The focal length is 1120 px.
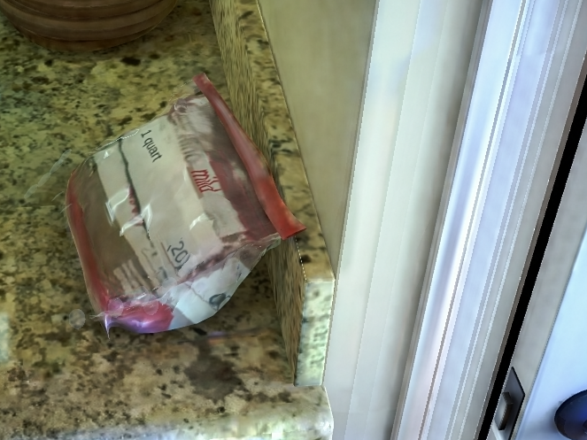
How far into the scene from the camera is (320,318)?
0.714m

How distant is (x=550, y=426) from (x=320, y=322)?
0.184 meters

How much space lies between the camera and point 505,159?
0.638 meters

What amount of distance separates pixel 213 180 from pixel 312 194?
0.074 meters

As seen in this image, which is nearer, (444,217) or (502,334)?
(444,217)

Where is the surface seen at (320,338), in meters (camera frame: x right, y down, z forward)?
(0.017, 0.077, 0.727)

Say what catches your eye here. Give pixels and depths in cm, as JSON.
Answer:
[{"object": "clear plastic bag", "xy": [171, 233], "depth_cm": 75.4}]

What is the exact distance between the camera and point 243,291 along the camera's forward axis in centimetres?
81.9

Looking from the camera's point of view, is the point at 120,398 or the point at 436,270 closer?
the point at 436,270

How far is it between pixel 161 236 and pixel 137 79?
11.49 inches

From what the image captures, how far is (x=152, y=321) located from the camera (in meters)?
0.770

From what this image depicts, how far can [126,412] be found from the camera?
2.390ft

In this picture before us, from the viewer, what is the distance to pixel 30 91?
98.2 centimetres

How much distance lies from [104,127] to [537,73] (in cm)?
45.5

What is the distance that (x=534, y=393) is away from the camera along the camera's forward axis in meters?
0.741

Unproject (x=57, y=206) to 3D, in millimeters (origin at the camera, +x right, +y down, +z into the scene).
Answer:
(-184, -10, 872)

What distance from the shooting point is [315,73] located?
0.725m

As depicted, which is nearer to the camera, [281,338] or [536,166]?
[536,166]
